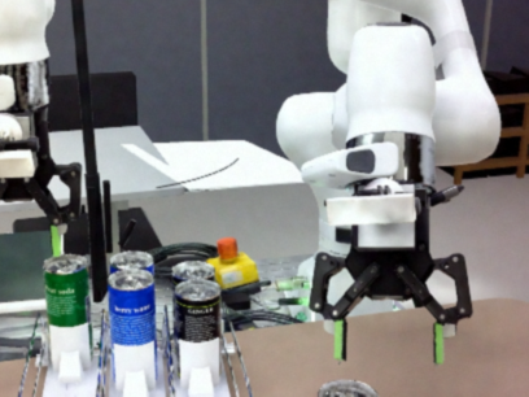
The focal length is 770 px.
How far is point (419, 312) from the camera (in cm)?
107.4
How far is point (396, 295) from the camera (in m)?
0.740
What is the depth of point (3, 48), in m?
0.762
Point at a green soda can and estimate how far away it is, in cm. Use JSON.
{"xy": [65, 282], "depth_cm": 88.1}
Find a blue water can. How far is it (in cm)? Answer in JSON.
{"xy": [125, 323], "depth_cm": 84.8}
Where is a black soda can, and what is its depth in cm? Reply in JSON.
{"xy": [188, 302], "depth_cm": 85.0}
